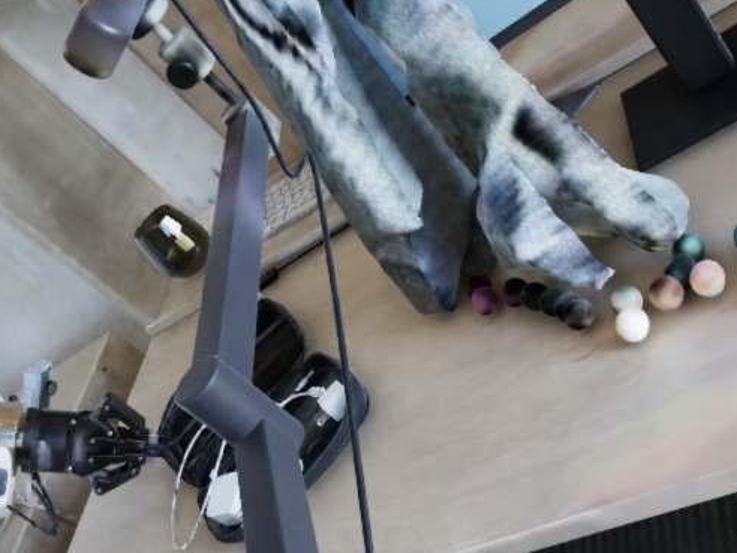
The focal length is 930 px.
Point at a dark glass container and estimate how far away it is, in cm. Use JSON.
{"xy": [173, 251], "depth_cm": 137.8}
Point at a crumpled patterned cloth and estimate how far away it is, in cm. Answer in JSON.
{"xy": [339, 108], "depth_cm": 80.9}
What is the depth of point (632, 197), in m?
0.752
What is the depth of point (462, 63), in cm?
74.1
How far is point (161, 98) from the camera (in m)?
1.464
